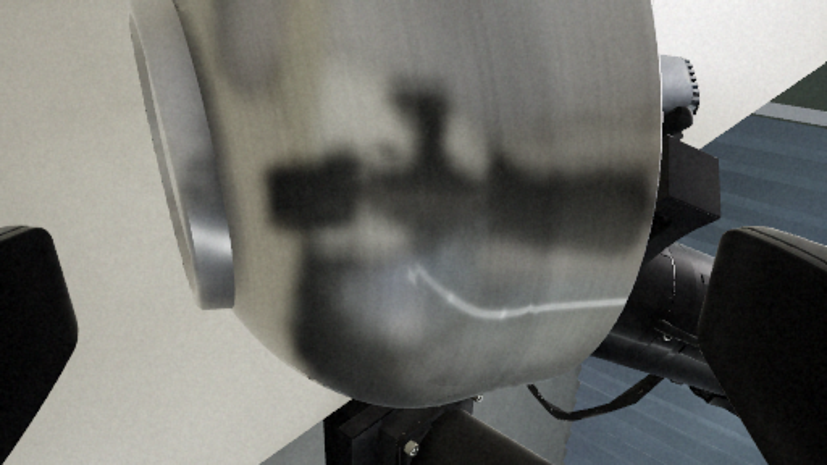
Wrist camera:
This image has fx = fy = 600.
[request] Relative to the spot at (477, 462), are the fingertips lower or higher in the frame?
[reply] In the frame, the fingertips appear higher than the spot at (477, 462).
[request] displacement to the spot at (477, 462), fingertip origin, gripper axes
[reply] About 4.3 centimeters right, 24.9 centimeters down and 19.2 centimeters forward.
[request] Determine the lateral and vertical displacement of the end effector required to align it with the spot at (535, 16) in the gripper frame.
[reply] The in-plane displacement from the gripper axis to the spot at (535, 16) amounts to 2.1 centimeters right and 3.7 centimeters up.
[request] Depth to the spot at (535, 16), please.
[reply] Around 8.4 centimeters.
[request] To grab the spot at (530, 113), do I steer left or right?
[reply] The answer is right.
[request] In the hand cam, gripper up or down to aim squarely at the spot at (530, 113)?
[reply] Nudge it up.
